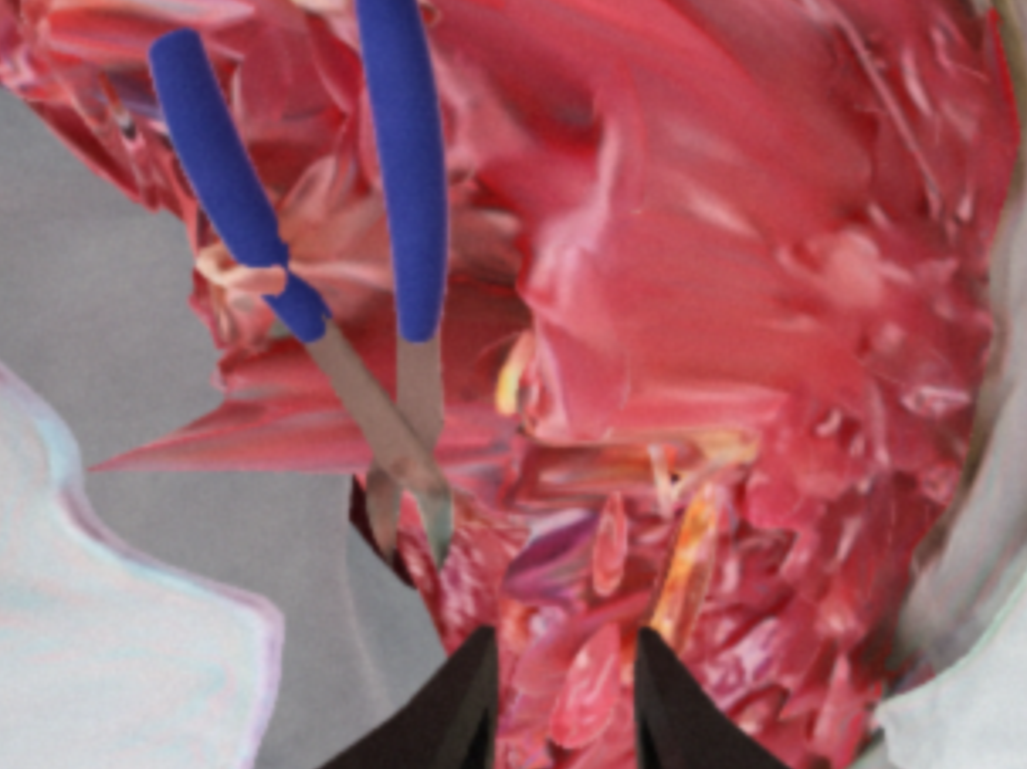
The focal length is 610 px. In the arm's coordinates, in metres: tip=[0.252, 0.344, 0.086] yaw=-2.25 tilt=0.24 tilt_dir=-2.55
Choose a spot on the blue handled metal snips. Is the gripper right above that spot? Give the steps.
Blue handled metal snips: at (418, 147)
Where the gripper would land: (501, 415)
Offset right in the picture ≈ -0.017 m
Offset up in the picture ≈ 0.084 m
Picture right, in the arm's axes = (cos(yaw), sin(yaw)) = (cos(-2.25), sin(-2.25)) = (-0.628, -0.778)
Picture up, in the arm's axes = (-sin(yaw), cos(yaw)) = (0.778, -0.628)
Move = offset right × picture right + offset up × picture up = -0.017 × (-0.628, -0.778) + 0.084 × (0.778, -0.628) = (0.076, -0.040) m
New position = tip + move = (0.252, 0.344) + (0.076, -0.040) = (0.328, 0.304) m
Distance to move = √(0.076² + (-0.040)²) = 0.086 m
Lined up (within 0.02 m)? 0.086 ≥ 0.02, so no
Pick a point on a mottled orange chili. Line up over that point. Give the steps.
Mottled orange chili: at (666, 611)
Where the gripper would land: (501, 415)
Offset right in the picture ≈ 0.060 m
Offset up in the picture ≈ -0.094 m
Picture right, in the arm's axes = (cos(yaw), sin(yaw)) = (cos(-2.25), sin(-2.25)) = (-0.628, -0.778)
Picture up, in the arm's axes = (-sin(yaw), cos(yaw)) = (0.778, -0.628)
Move = offset right × picture right + offset up × picture up = 0.060 × (-0.628, -0.778) + (-0.094) × (0.778, -0.628) = (-0.111, 0.012) m
New position = tip + move = (0.252, 0.344) + (-0.111, 0.012) = (0.141, 0.356) m
Distance to move = √((-0.111)² + 0.012²) = 0.112 m
Lined up before the move (within 0.02 m)? 0.112 ≥ 0.02, so no
